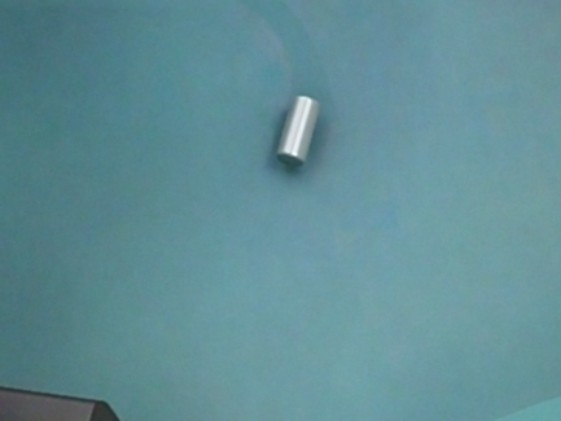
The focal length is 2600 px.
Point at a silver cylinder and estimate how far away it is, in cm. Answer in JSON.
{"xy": [299, 130], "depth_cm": 53.2}
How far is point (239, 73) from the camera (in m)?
0.546
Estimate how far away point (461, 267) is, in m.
0.524
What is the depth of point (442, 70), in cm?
54.1
